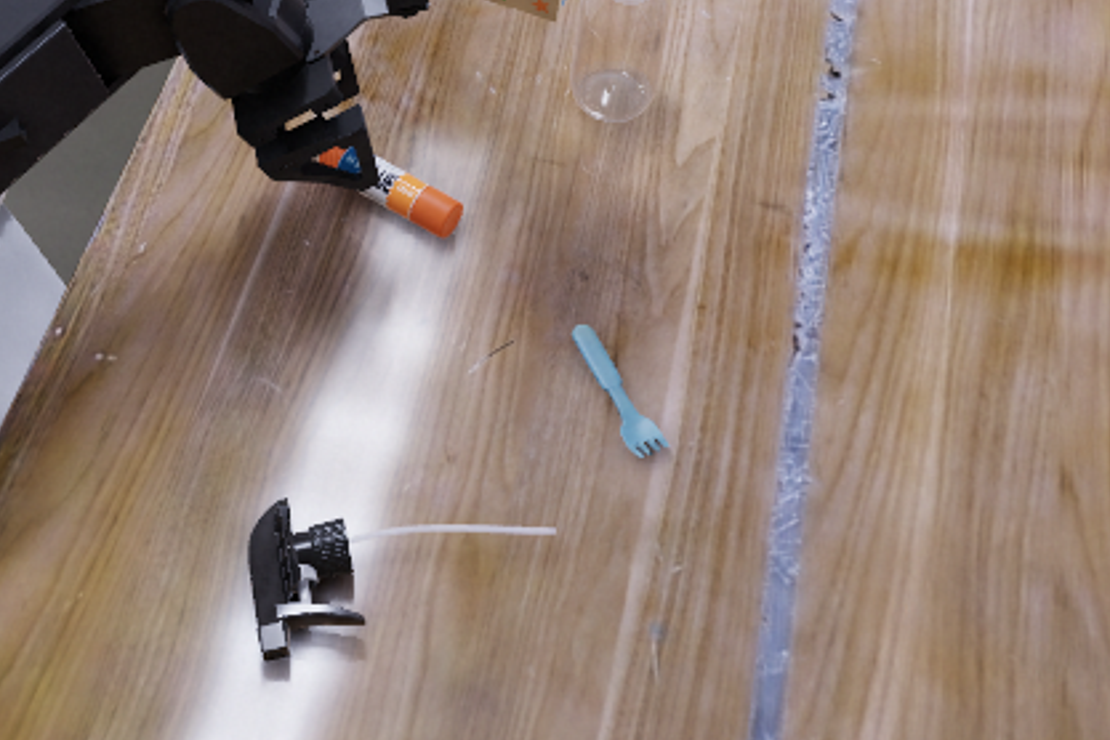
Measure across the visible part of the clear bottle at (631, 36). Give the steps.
Real size ≈ 6.3 cm
Edge pixels: (574, 27), (664, 42)
Apparent size = √((664 - 574)² + (42 - 27)²) = 91 px
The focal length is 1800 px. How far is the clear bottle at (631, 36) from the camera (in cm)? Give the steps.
Distance = focal length × real size / apparent size = 1800 × 6.3 / 91 = 124.6 cm
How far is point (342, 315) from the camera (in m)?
1.157
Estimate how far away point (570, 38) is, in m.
1.338
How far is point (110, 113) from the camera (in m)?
2.340
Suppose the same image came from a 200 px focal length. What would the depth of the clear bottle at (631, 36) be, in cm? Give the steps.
Distance = focal length × real size / apparent size = 200 × 6.3 / 91 = 13.8 cm
